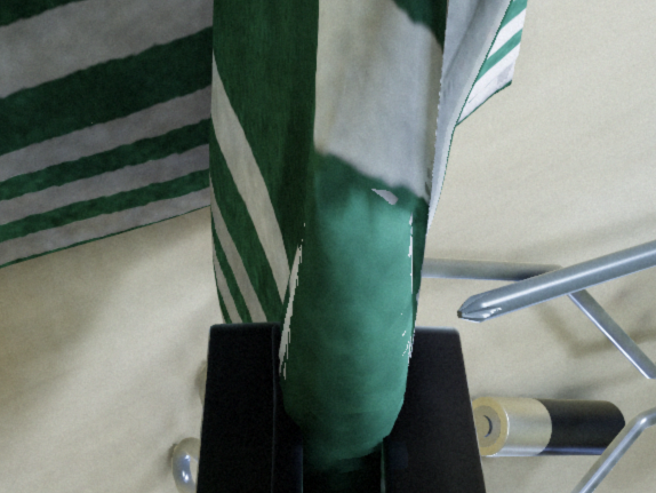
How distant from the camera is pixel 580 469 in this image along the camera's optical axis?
1.402 feet

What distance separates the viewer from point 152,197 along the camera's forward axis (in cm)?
25.3

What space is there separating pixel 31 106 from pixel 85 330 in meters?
0.06

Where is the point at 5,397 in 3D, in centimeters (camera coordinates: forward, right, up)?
(27.6, -5.9, -2.8)

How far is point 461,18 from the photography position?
0.10 meters

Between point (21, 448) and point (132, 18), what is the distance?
0.331ft

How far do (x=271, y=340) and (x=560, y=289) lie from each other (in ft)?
0.66

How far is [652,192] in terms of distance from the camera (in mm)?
350

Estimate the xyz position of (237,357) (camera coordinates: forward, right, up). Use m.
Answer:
(0.114, -0.007, -0.008)

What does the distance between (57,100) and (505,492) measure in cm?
22.3

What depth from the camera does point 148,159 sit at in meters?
0.25

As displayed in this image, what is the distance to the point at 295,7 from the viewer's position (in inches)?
5.68

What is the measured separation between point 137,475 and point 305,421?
216 mm

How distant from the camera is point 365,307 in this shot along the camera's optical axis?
10.2cm

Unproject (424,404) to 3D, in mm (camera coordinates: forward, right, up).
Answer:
(110, 7, -11)

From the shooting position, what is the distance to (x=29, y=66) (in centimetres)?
22.1

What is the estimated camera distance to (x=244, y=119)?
186 mm

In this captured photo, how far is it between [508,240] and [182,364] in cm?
8.0
